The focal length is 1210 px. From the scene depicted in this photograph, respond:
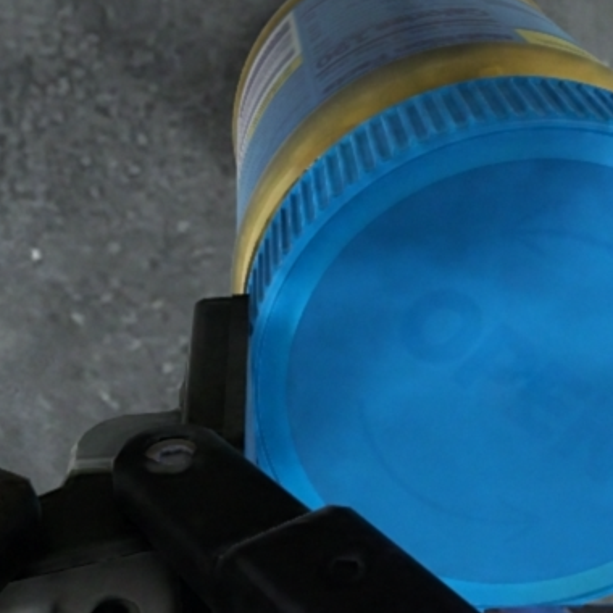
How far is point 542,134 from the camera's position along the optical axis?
14.1cm

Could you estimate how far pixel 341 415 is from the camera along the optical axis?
15.6cm

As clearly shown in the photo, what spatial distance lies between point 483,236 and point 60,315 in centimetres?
16.3

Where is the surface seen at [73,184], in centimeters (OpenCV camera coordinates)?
(-5.3, -2.8, 27.5)

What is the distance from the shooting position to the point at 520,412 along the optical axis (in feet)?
0.52

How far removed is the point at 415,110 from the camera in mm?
153

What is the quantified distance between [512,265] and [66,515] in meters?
0.06

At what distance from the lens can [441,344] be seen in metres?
0.15

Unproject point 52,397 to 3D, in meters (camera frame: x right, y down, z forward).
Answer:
(-0.062, 0.022, 0.297)

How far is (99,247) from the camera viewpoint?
11.10 inches

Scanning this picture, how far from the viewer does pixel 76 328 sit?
290 millimetres

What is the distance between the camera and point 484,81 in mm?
155

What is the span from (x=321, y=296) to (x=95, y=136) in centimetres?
13.7

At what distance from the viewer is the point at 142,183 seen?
276mm

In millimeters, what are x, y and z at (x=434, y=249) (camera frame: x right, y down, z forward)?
(16, -7, 147)
